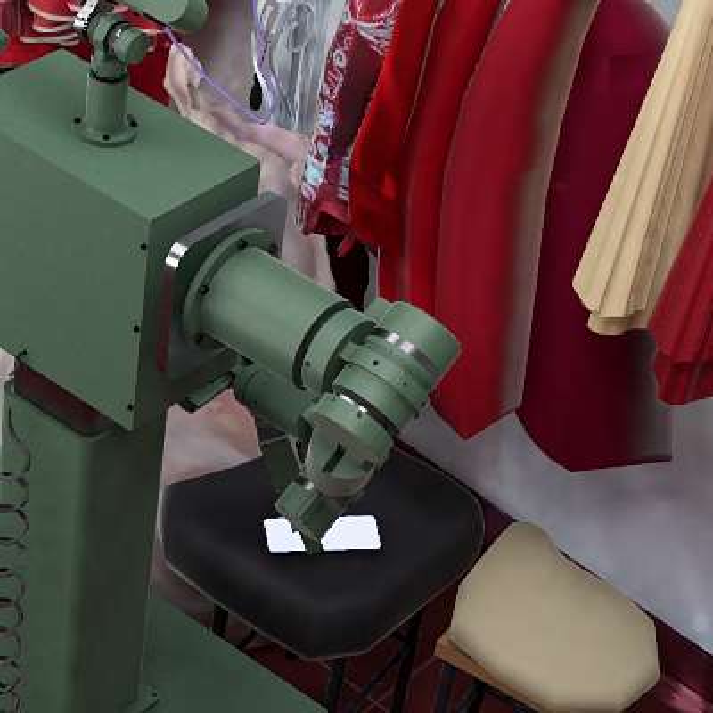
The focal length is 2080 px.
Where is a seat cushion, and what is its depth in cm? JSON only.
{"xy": [590, 635], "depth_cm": 289.0}
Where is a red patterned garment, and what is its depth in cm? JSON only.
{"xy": [355, 27], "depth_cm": 269.5}
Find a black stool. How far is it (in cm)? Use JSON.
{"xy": [302, 589], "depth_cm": 284.7}
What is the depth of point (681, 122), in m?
2.513
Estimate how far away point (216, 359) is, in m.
2.382
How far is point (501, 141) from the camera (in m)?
2.706
